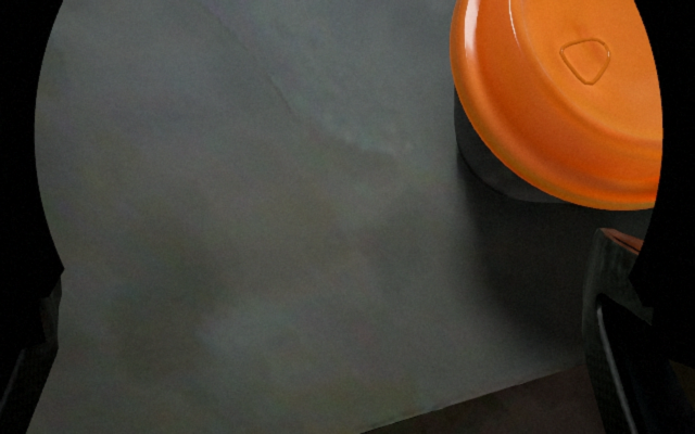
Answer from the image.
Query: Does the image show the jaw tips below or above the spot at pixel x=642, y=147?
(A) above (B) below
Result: (B) below
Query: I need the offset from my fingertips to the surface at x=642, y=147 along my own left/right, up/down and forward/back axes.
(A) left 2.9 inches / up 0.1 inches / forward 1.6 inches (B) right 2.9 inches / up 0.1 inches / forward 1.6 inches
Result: (B) right 2.9 inches / up 0.1 inches / forward 1.6 inches
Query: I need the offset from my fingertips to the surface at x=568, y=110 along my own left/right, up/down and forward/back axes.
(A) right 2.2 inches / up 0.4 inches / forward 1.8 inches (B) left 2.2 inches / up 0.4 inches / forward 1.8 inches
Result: (A) right 2.2 inches / up 0.4 inches / forward 1.8 inches
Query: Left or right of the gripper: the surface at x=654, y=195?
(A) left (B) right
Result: (B) right
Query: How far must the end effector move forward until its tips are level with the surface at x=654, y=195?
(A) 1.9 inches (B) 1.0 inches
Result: (A) 1.9 inches
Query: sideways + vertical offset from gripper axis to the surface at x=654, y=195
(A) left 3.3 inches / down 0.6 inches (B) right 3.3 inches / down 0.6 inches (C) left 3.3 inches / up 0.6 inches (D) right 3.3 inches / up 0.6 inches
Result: (B) right 3.3 inches / down 0.6 inches
